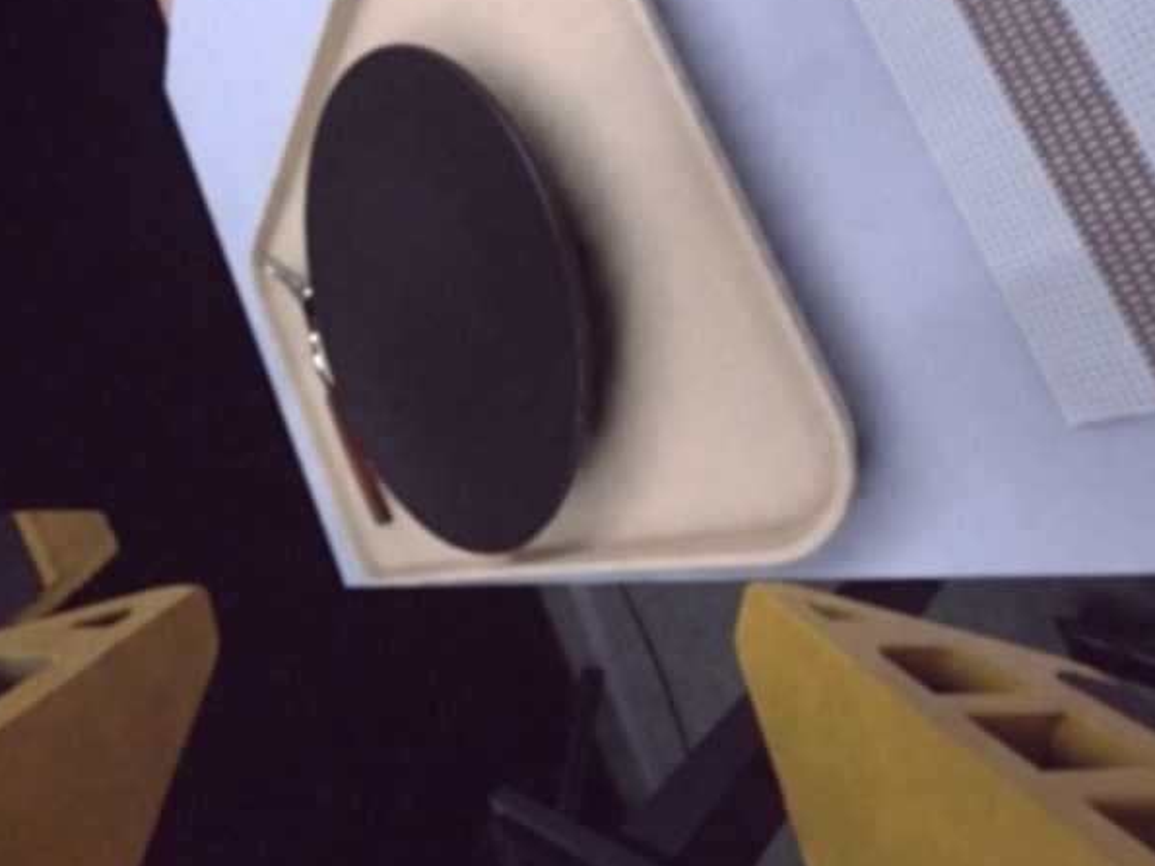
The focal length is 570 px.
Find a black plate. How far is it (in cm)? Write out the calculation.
Location: (486, 286)
Edge pixels: (390, 43), (503, 554)
Apparent size = sqrt((503 - 390)^2 + (554 - 43)^2) = 523 px
Physical size ≈ 19.7 cm
Depth = focal length * physical size / apparent size = 570 * 19.7 / 523 = 21.5 cm
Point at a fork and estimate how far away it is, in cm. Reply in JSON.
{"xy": [369, 496], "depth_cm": 36.8}
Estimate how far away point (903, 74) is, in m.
0.114
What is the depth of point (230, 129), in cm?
44.2
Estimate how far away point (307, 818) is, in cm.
113.4
